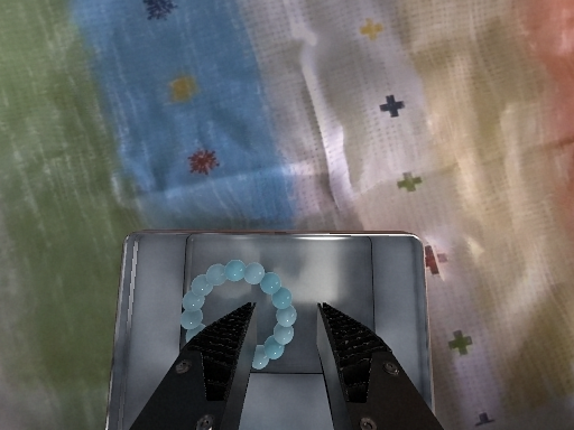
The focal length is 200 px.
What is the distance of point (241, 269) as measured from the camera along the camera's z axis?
11.6 cm

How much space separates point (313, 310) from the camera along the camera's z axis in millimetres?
156

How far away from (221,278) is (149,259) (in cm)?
4.4

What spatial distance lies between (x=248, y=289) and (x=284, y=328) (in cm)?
4.9

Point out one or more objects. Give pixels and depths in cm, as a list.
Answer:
- light blue bead bracelet (196,300): 11.8 cm

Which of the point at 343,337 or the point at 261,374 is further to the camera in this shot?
the point at 261,374

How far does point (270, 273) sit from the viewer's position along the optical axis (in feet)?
0.389

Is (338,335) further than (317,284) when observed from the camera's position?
No

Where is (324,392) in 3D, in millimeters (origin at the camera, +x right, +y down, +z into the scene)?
(24, 116, 132)

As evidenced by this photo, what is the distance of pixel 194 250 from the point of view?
161 mm

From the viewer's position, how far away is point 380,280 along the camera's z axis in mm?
144

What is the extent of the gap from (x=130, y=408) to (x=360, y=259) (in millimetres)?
163

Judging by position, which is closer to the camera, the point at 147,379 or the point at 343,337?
the point at 343,337

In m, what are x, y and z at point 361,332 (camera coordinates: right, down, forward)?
(0.034, 0.053, 0.092)

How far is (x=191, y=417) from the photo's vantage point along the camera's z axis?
0.057 meters

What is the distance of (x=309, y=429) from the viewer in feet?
0.348

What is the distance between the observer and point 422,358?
10.1 cm
